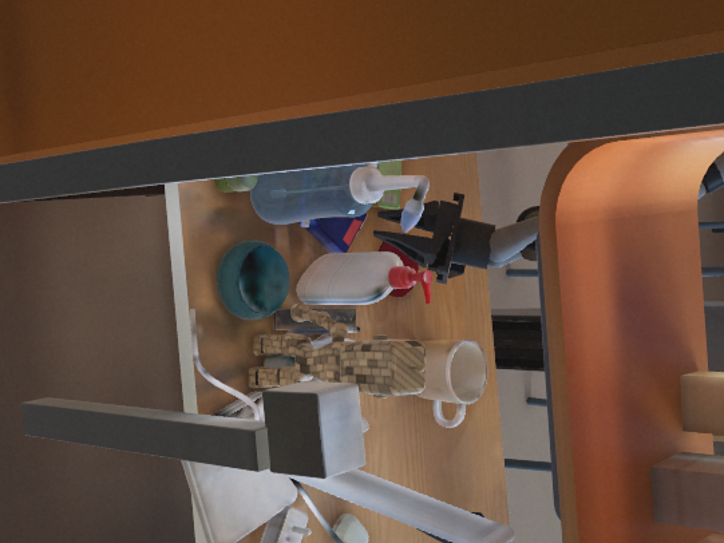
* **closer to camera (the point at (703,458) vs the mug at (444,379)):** The point at (703,458).
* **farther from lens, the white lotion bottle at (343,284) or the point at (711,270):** The point at (711,270).
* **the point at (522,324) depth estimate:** 1.98 m.
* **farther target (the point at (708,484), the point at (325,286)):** The point at (325,286).
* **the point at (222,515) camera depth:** 1.25 m.
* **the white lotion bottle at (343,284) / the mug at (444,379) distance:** 0.24 m.
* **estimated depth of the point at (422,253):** 1.33 m.
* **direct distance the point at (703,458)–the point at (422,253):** 0.45 m.
